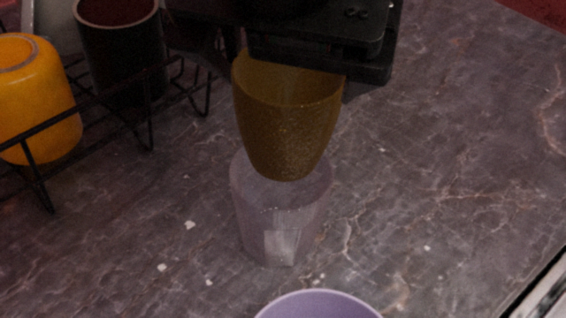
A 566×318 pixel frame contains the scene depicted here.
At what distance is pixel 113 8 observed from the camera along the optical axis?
480 millimetres

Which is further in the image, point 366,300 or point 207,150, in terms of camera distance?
point 207,150

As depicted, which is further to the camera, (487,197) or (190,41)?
(487,197)

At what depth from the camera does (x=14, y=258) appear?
0.429 metres

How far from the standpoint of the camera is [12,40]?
1.424 feet

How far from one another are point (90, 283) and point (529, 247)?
38.8 centimetres

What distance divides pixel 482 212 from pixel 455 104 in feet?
0.531

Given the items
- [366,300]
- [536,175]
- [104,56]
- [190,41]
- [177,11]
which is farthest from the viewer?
[536,175]

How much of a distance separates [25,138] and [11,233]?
130 mm

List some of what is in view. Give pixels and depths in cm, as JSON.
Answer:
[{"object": "black dish rack", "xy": [61, 116], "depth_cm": 37.7}]

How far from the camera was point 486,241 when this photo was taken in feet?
1.517

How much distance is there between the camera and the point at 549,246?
0.461 metres

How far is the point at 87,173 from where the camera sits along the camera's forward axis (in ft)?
1.634

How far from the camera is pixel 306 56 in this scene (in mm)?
237

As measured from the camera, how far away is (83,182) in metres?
0.490

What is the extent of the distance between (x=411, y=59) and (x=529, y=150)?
0.191 metres

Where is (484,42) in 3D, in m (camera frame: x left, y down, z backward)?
(-0.277, -0.160, -0.692)

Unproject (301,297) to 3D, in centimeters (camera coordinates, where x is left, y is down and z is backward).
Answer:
(-1.0, 7.7, -27.9)
